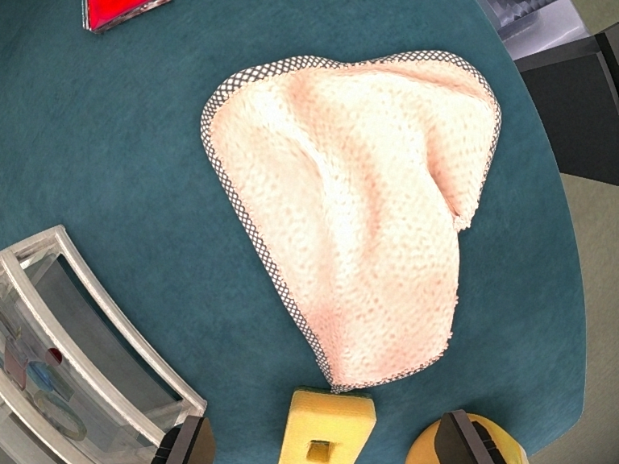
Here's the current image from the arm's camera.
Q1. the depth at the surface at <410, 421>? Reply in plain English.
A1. In camera coordinates, the surface at <410, 421> has a depth of 0.253 m.

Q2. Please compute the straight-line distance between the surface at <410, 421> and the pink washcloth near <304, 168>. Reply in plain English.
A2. The distance from the surface at <410, 421> to the pink washcloth near <304, 168> is 0.259 m.

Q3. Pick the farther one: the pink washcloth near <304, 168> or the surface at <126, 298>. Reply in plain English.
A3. From the camera's viewpoint, the farther of the pink washcloth near <304, 168> and the surface at <126, 298> is the surface at <126, 298>.

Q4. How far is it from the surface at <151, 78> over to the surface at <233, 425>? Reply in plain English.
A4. The real-world distance between the surface at <151, 78> and the surface at <233, 425> is approximately 0.310 m.

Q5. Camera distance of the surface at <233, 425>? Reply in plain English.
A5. The distance between the lens and the surface at <233, 425> is 0.260 m.

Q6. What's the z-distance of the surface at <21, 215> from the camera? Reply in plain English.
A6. The surface at <21, 215> appears at a camera distance of 0.203 m.

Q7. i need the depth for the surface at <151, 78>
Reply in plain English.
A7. Seen from the camera, the surface at <151, 78> lies at a depth of 0.173 m.

